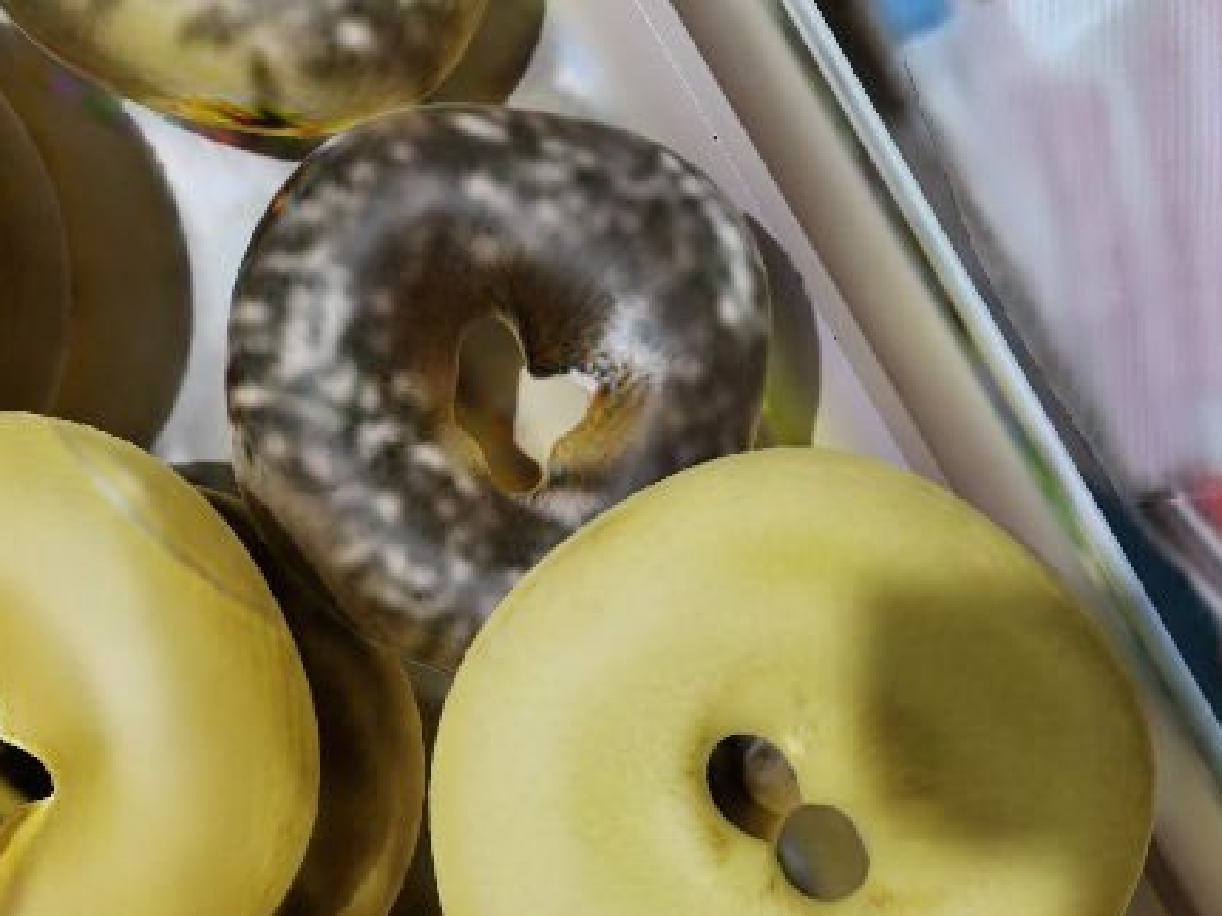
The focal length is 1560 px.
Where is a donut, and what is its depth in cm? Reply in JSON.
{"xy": [494, 228], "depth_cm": 18.0}
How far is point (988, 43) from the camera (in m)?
0.370
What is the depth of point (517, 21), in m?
0.206
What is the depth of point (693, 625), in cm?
16.3
